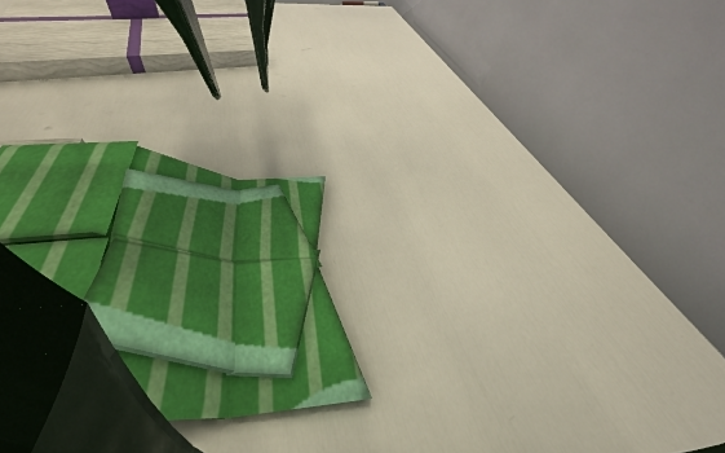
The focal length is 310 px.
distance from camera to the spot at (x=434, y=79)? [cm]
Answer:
43.2
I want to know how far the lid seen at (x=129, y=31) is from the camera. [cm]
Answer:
34.3
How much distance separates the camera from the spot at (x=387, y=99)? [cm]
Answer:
37.9
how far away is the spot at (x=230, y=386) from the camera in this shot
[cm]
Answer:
15.4
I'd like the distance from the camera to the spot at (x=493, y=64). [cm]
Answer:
42.0
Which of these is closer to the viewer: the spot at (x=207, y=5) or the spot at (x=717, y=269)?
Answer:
spot at (x=717, y=269)
